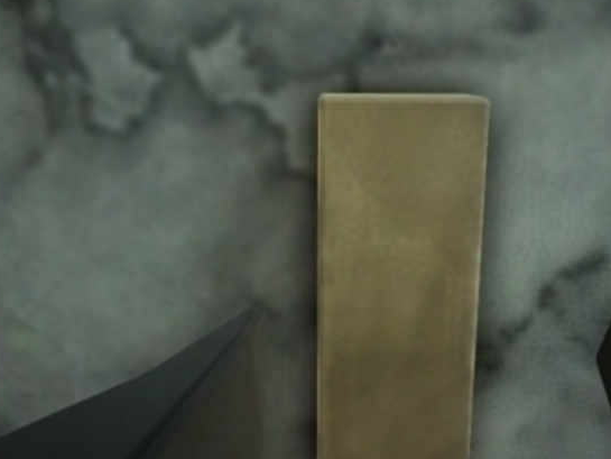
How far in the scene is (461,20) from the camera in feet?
0.378

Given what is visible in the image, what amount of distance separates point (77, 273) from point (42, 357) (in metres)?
0.017

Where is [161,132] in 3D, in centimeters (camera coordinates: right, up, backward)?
(-2.4, 1.6, -11.9)

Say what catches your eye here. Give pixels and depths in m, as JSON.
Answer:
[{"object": "wooden block", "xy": [422, 280], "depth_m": 0.110}]

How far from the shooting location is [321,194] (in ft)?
0.351

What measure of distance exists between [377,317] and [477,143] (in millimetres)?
30

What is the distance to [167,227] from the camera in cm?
12.3

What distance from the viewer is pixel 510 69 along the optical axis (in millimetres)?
117

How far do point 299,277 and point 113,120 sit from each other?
0.133ft

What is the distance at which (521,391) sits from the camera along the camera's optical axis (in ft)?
0.427

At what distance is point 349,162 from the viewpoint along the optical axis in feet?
0.346

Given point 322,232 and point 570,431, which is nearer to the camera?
point 322,232

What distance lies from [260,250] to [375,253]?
24 millimetres

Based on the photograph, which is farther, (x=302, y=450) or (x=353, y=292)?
(x=302, y=450)

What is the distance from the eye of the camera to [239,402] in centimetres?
7.3

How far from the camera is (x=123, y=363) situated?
12.8 cm

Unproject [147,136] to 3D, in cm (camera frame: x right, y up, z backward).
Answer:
(-2.6, 1.5, -11.9)
